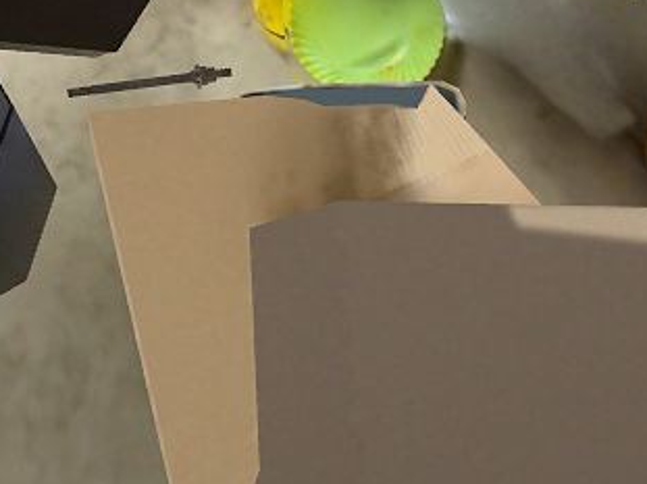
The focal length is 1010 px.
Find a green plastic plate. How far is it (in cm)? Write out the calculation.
Pixel: (333, 30)
Edges: (283, 12), (442, 12)
Size in pixels = 442 - 283 = 159 px
Actual size ≈ 16.9 cm
Distance from the camera = focal length * actual size / size in pixels = 1010 * 16.9 / 159 = 107.4 cm
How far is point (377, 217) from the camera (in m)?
0.690
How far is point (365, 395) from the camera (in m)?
0.642
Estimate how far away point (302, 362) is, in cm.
67.2
